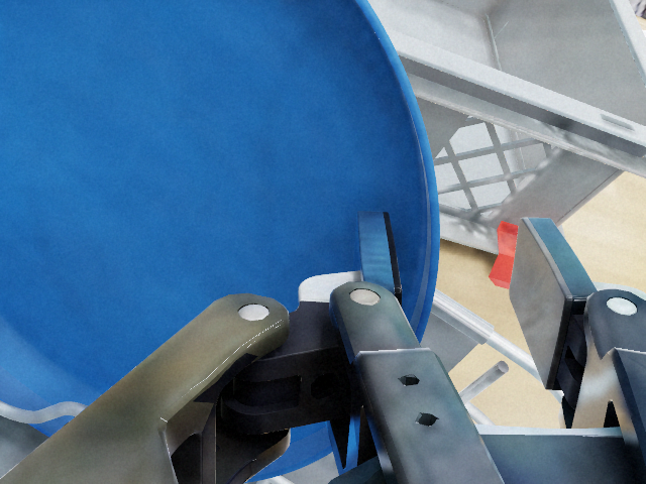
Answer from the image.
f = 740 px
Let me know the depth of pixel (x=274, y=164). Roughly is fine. The depth is 0.19 m.
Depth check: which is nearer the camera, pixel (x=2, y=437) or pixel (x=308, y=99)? Looks like pixel (x=308, y=99).
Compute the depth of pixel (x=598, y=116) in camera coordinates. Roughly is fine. Roughly 0.38 m.
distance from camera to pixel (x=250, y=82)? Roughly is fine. 0.19 m from the camera.
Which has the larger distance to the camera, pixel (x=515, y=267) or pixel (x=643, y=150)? Pixel (x=643, y=150), I'd say.
